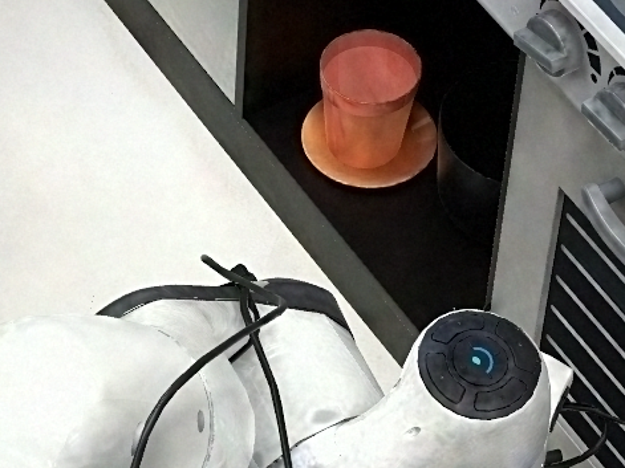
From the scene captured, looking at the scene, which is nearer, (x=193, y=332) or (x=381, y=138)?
(x=193, y=332)

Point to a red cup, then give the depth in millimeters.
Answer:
[357, 131], 2246 millimeters

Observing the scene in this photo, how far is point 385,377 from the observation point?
226.4 cm

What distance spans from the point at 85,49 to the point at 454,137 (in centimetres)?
35.7

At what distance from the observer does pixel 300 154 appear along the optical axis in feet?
7.531

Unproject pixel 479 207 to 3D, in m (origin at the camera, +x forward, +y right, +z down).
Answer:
(2.199, 0.120, -0.019)

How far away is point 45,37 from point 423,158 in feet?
1.204

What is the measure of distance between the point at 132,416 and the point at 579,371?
0.649 meters

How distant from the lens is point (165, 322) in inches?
61.60

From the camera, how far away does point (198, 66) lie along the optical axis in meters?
2.355

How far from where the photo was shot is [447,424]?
168.8cm

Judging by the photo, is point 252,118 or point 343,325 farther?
point 252,118

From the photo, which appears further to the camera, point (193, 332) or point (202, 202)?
point (202, 202)

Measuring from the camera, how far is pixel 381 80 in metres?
2.293

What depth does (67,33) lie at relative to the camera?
8.125ft

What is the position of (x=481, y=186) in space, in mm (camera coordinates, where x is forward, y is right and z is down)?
(2180, 120, -34)

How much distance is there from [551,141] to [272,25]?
0.387 metres

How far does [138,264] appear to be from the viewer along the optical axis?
2.323 meters
